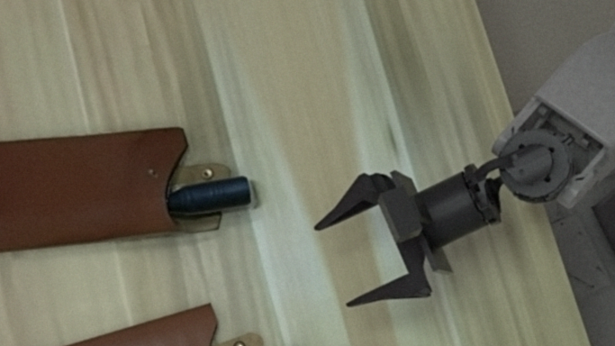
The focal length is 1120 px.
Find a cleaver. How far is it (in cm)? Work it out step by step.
Pixel: (228, 190)
Opposite edges: (167, 203), (251, 189)
Size in the image = √((251 - 167)² + (203 - 189)²) = 85 px
Actual size ≈ 8.5 cm
Depth = focal length · actual size / size in the image = 1120 · 8.5 / 85 = 112.0 cm
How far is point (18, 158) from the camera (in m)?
1.144
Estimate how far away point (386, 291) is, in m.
1.046
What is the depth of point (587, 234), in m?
1.741
